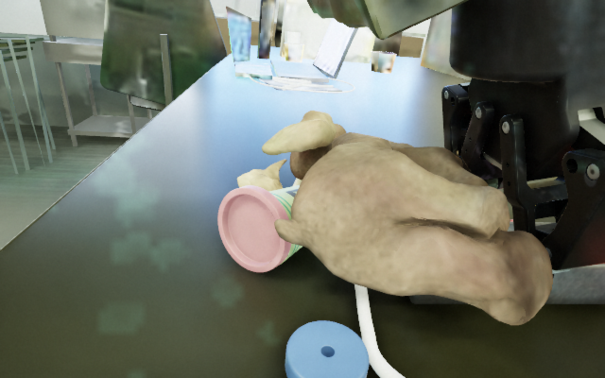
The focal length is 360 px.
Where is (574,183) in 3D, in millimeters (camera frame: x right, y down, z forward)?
(106, -2, 142)

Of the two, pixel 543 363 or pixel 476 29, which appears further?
pixel 543 363

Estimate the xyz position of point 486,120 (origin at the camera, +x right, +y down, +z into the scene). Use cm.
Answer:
(9.7, -3.6, 19.3)

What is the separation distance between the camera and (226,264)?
0.750 ft

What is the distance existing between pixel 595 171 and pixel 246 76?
81.1 cm

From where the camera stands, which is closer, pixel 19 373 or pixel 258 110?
pixel 19 373

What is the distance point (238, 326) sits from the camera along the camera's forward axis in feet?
0.60

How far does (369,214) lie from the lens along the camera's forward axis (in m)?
0.18

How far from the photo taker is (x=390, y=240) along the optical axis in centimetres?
17.4

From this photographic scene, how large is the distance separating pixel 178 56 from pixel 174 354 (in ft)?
4.90

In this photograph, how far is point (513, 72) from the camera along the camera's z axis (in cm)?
14.8

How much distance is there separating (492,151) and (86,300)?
23.3 centimetres

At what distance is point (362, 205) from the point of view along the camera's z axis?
178mm

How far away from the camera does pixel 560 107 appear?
147mm

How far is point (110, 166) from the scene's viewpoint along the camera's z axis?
349mm

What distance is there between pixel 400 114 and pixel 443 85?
0.48 m

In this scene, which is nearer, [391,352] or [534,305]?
[534,305]
